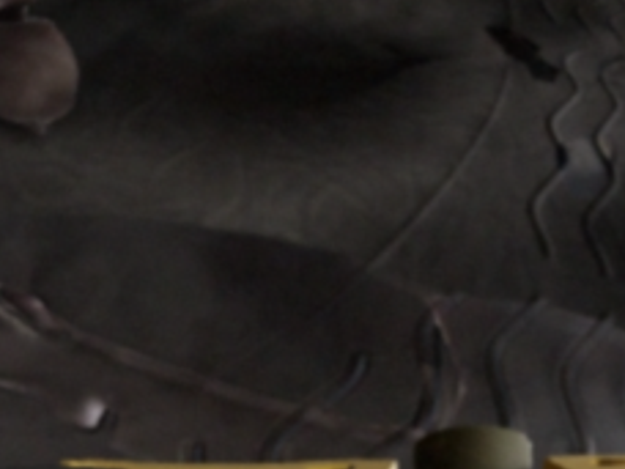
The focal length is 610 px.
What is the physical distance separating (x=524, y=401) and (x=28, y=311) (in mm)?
120

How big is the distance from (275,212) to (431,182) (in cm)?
4.8

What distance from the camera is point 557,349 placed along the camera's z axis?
0.142 metres

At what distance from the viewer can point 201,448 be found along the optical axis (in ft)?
0.406

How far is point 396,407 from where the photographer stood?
5.20 inches

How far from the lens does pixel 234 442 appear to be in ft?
0.411

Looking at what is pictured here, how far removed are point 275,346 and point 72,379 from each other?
48 mm

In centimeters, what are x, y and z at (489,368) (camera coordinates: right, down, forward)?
(4.0, 3.2, 13.8)

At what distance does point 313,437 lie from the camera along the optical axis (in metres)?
0.127

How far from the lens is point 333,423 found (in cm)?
12.9

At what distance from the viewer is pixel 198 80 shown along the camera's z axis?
205 millimetres

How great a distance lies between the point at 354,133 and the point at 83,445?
123mm

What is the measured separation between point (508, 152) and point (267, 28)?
0.107 metres

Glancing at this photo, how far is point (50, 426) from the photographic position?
0.123 metres

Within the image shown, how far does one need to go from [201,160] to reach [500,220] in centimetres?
8.9

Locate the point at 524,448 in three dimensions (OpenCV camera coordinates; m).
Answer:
(0.023, 0.025, 0.063)

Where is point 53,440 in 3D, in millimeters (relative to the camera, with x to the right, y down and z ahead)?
(-57, 45, 122)

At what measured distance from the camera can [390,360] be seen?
14.0 centimetres
